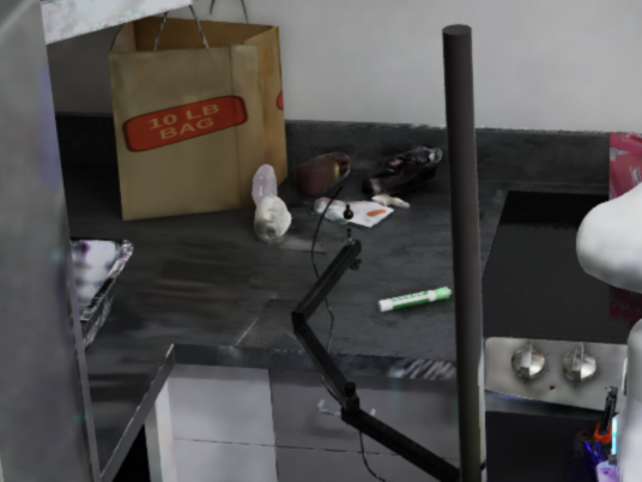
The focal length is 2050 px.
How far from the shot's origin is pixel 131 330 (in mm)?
3300

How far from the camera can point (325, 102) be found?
147.31 inches

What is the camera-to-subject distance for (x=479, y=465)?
270.1 centimetres

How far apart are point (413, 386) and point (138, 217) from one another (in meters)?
0.70

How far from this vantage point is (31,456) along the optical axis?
2250 mm

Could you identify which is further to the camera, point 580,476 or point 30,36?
point 580,476

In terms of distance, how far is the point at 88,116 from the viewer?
12.570 feet

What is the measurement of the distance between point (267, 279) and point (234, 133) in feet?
1.05

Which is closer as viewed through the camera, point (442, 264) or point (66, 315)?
point (66, 315)

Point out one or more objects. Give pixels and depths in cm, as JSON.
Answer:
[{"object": "dark glossy package", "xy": [394, 172], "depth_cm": 367.6}, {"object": "paper bag", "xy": [219, 137], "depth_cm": 361.3}, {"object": "green marker", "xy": [399, 300], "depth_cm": 330.6}, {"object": "dark maroon package", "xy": [316, 180], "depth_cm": 368.5}, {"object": "stove knob", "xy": [579, 366], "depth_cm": 310.4}]

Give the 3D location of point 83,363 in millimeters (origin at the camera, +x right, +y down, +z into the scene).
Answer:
(-279, 144, 2408)

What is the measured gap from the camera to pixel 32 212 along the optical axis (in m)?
2.22

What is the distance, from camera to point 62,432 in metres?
2.35

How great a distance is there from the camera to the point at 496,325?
3.24 meters

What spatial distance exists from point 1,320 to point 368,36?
1.64m

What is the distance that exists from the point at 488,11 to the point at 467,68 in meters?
1.16

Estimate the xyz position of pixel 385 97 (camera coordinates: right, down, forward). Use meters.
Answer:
(0.116, -0.259, 3.712)

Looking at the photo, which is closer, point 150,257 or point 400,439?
point 400,439
